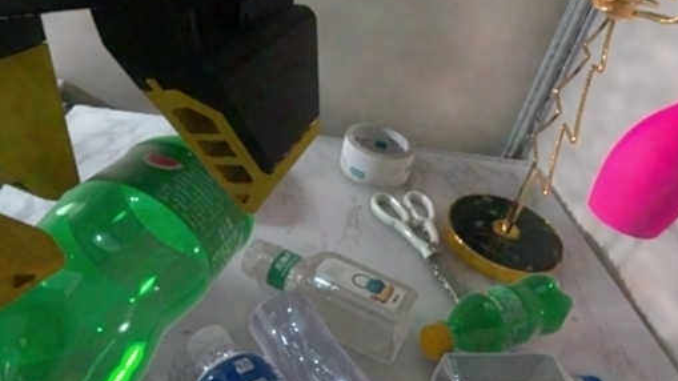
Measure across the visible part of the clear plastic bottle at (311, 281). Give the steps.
Real size ~ 16.2 cm
Opposite edges: (247, 250), (407, 329)
Apparent size = sqrt((407 - 247)**2 + (329 - 250)**2) = 178 px
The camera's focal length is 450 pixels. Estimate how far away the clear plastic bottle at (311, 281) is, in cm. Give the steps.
Distance = focal length * real size / apparent size = 450 * 16.2 / 178 = 41.0 cm
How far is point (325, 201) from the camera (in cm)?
56.9
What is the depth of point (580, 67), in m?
0.464
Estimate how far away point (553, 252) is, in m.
0.556
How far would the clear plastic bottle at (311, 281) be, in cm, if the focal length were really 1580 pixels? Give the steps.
Distance = focal length * real size / apparent size = 1580 * 16.2 / 178 = 143.8 cm
